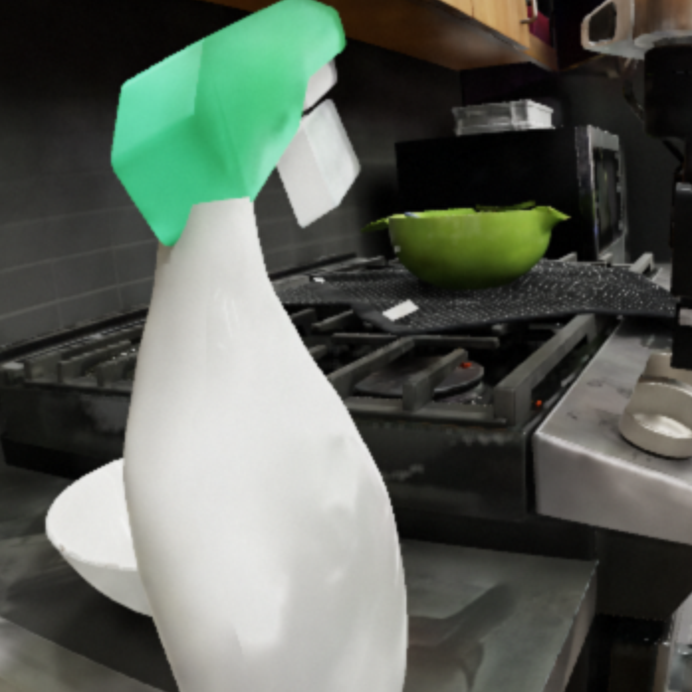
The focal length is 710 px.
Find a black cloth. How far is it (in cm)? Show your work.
Location: (550, 282)
Edge pixels: (315, 307), (657, 284)
Size in the image = sqrt((657 - 315)^2 + (307 - 284)^2) = 343 px
Physical size ≈ 37.9 cm
Distance = focal length * physical size / size in the image = 710 * 37.9 / 343 = 78.5 cm
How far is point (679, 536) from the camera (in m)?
0.37
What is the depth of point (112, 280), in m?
0.81
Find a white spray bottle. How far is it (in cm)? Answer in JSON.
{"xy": [258, 599], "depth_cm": 19.9}
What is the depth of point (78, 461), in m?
0.58
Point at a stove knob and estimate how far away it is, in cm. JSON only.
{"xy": [661, 425], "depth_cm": 39.1}
